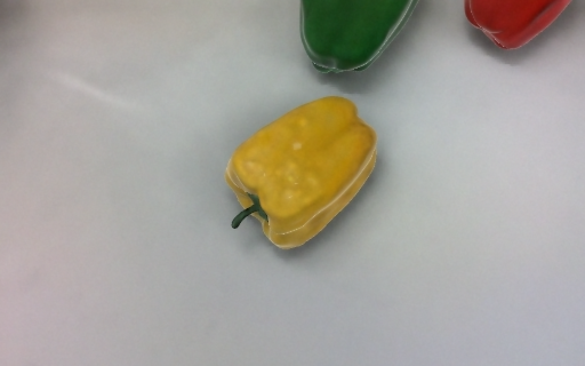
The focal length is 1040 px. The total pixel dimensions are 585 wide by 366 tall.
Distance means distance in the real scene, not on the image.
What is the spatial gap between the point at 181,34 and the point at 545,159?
0.250m

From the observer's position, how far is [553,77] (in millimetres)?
638

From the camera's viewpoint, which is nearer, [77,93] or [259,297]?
[259,297]

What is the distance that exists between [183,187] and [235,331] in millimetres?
99

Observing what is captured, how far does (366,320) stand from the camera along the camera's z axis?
2.087ft

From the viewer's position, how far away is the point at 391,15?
604mm

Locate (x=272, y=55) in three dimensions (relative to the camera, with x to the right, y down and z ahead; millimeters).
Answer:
(-13, -83, 674)

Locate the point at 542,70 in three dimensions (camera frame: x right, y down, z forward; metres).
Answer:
(0.154, -0.069, 0.640)

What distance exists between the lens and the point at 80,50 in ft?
2.298

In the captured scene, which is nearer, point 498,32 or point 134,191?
point 498,32

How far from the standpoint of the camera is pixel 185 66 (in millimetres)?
684

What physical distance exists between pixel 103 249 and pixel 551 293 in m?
0.284

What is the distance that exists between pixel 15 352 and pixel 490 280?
30.9 cm

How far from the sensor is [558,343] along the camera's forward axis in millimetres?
613

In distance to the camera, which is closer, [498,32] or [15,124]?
[498,32]

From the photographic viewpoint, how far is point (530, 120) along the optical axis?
0.636 metres

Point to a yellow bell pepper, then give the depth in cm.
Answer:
[312,167], 59.7 cm

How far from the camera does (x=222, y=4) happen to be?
2.252 ft
